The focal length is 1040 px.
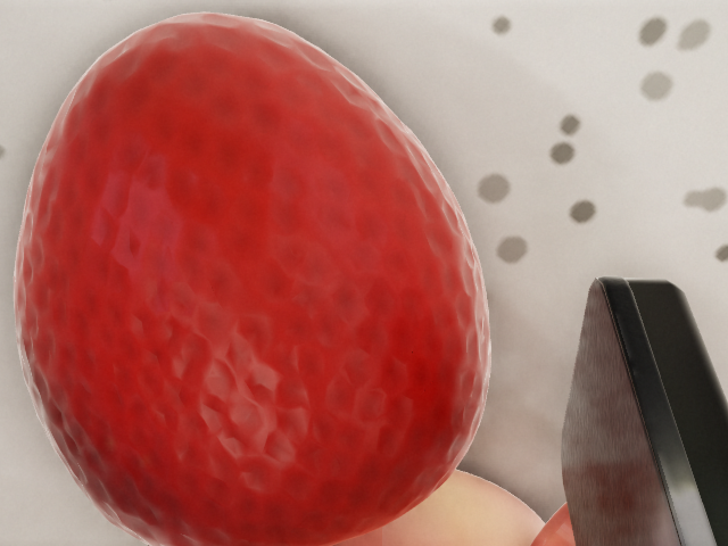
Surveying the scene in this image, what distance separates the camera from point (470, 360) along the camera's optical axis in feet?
0.268

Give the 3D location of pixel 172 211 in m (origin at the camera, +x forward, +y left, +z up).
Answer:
(0.073, 0.014, 0.004)

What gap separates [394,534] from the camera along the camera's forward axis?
10.7 cm

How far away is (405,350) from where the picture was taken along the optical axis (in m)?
0.076

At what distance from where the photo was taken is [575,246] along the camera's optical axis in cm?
10.9

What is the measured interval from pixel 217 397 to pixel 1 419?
0.184ft

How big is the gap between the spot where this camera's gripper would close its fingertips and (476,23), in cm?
4.0

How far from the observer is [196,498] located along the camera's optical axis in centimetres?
7.8

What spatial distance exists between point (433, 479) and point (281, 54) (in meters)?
0.035

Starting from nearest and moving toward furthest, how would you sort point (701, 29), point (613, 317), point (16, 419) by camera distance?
point (613, 317) → point (701, 29) → point (16, 419)

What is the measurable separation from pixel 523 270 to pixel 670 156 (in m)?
0.019

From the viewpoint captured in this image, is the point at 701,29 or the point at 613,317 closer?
the point at 613,317

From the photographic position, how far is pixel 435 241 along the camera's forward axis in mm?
79

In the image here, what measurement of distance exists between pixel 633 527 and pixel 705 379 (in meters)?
0.011

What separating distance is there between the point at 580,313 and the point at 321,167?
0.048 meters

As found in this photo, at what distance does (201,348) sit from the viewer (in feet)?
0.240

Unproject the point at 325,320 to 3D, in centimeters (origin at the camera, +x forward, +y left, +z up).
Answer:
(7.3, 0.3, -0.3)

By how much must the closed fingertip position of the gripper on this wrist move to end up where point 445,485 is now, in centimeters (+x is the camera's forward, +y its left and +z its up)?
(2.9, -2.5, -2.0)

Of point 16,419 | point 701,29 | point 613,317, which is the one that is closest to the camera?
point 613,317

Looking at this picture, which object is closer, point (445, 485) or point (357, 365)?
point (357, 365)

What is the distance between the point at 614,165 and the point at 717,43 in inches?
0.58

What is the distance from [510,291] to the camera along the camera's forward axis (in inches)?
4.38

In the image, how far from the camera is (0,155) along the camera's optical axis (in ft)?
0.342

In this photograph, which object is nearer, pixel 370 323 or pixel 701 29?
pixel 370 323

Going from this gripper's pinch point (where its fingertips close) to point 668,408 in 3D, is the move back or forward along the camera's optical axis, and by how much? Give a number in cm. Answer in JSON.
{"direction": "back", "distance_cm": 2.3}

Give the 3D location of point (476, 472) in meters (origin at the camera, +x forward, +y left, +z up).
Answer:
(0.123, -0.013, -0.023)

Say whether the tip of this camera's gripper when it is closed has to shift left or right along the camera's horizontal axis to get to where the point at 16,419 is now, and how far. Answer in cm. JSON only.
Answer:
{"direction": "left", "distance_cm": 2.4}
